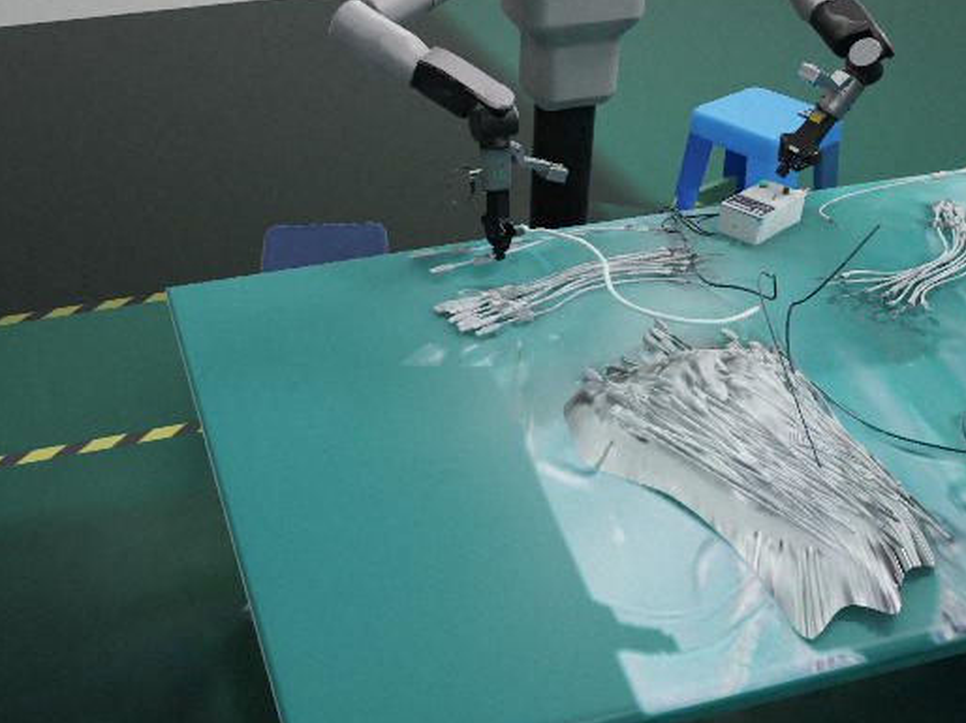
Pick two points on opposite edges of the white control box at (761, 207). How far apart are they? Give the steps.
Real span ≈ 10.8 cm
Edge pixels: (751, 188), (776, 234)
Span in the image = √((776 - 751)² + (234 - 188)²) = 52 px
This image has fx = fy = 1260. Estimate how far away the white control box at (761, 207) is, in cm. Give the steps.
Distance from the camera = focal length × real span / span in the image = 1260 × 10.8 / 52 = 261.7 cm
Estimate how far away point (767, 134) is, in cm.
354.6
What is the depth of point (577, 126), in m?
2.63
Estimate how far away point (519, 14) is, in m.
2.49
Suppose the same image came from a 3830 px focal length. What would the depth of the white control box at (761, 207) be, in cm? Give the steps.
Distance from the camera = focal length × real span / span in the image = 3830 × 10.8 / 52 = 795.5 cm
